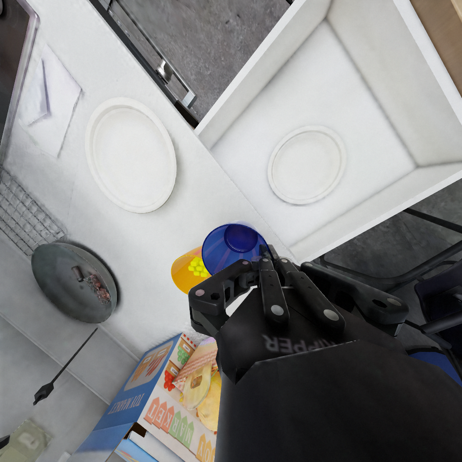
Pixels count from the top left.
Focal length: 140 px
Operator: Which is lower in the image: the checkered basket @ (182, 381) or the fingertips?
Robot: The checkered basket @ (182, 381).
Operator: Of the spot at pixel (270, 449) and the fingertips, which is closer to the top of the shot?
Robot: The fingertips.
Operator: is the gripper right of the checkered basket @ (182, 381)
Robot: Yes.
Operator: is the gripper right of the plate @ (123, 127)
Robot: Yes.
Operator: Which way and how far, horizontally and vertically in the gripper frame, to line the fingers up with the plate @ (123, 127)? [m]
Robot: Left by 0.23 m, up by 0.17 m.
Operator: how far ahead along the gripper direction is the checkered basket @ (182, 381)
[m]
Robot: Roughly 0.03 m.
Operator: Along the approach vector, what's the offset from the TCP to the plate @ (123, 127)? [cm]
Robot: Roughly 11 cm.
